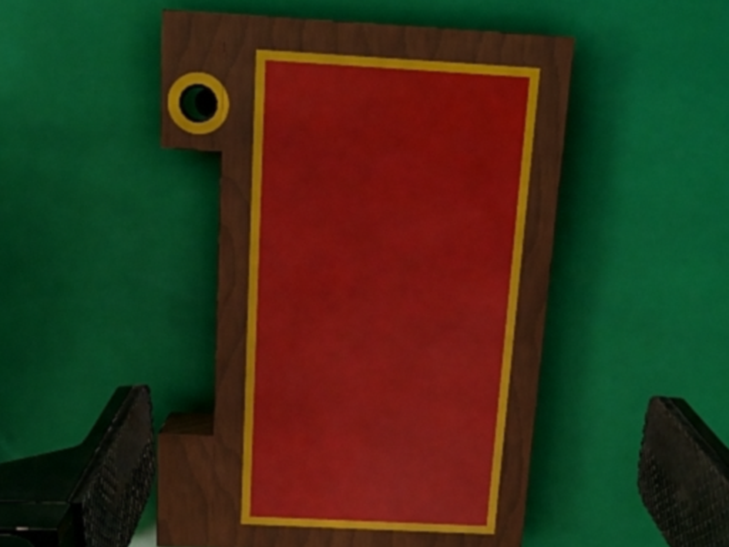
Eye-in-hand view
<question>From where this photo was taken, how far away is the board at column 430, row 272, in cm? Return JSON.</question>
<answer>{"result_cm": 18.7}</answer>
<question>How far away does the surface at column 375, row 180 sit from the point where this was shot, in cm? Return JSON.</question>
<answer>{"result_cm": 18.3}</answer>
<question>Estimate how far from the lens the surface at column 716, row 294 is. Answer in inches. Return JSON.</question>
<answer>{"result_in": 8.0}</answer>
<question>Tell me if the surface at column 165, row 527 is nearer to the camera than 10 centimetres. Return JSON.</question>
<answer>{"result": false}</answer>
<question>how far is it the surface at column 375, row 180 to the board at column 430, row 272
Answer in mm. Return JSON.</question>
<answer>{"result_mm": 24}</answer>
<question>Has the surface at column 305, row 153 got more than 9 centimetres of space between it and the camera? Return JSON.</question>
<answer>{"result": true}</answer>
